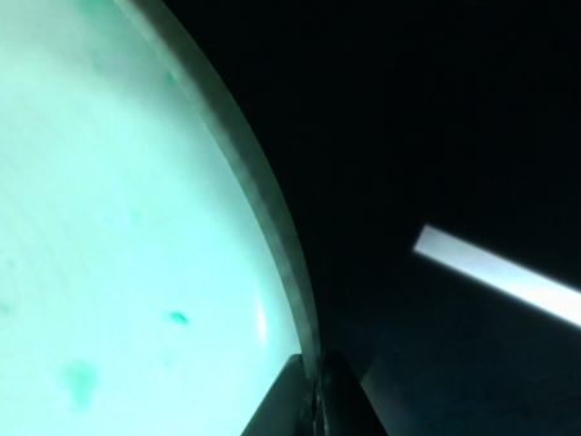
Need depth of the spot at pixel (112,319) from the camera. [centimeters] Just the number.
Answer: 12.4
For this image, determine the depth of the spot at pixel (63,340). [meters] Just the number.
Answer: 0.133
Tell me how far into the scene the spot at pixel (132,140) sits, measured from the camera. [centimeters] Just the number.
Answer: 10.2
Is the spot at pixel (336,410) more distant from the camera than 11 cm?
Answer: No
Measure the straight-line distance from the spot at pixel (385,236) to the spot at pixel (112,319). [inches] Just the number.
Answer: 2.4
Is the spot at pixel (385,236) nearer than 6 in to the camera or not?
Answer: Yes
